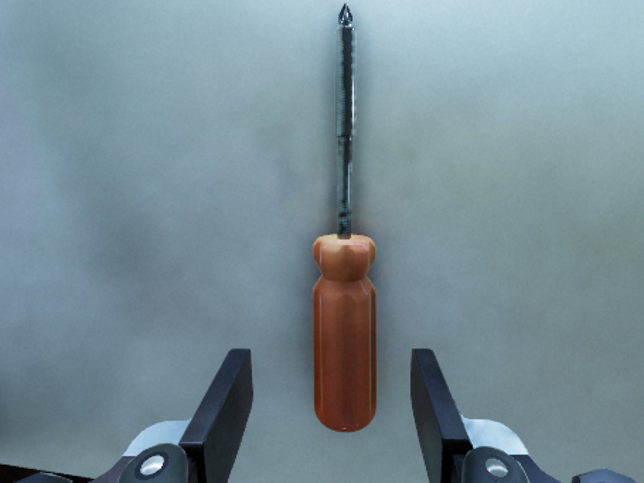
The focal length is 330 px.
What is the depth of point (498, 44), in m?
0.16
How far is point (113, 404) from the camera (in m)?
0.17
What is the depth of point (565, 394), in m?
0.18
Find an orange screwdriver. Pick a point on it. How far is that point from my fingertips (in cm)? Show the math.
Where the fingertips would meet: pixel (332, 368), depth: about 11.4 cm
Orange screwdriver: pixel (341, 349), depth: about 14.3 cm
Ahead = object depth - fingertip depth = 14.3 - 11.4 = 2.9 cm
Right of the fingertips: about 0.3 cm
Down from the fingertips: about 0.5 cm
Distance = sqrt(ahead^2 + right^2 + down^2) = sqrt(2.9^2 + 0.3^2 + 0.5^2) = 3.0 cm
